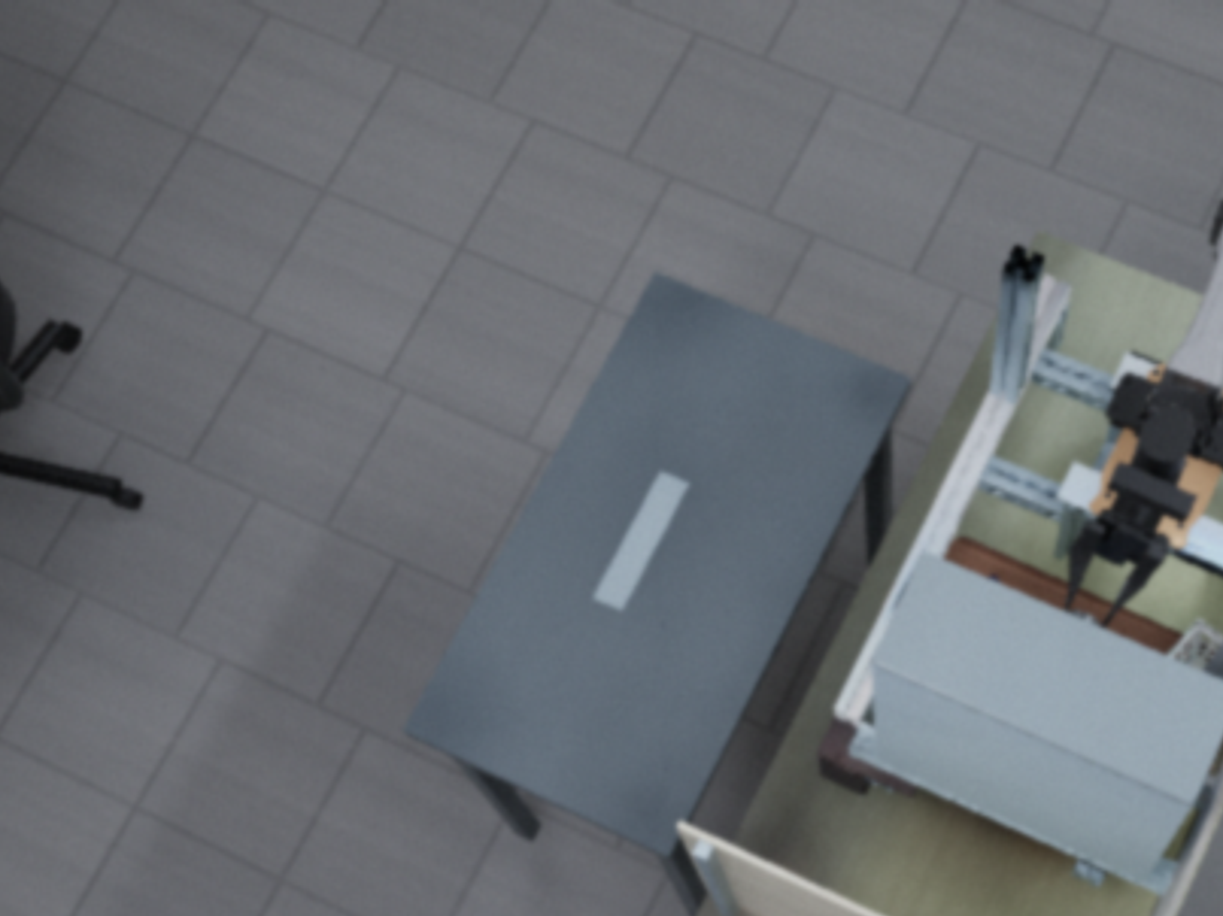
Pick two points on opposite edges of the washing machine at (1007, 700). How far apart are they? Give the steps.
Actual size ≈ 37.5 cm
Edges: (880, 643), (1201, 789)
Size in pixels = √((1201 - 880)² + (789 - 643)²) = 353 px
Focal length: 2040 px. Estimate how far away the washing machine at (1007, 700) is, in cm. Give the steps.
Distance from the camera = focal length · actual size / size in pixels = 2040 · 37.5 / 353 = 216.7 cm
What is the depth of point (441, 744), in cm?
286.1
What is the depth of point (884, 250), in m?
3.860
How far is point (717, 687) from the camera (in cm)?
285.8
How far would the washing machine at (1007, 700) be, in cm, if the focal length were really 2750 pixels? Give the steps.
Distance from the camera = focal length · actual size / size in pixels = 2750 · 37.5 / 353 = 292.1 cm
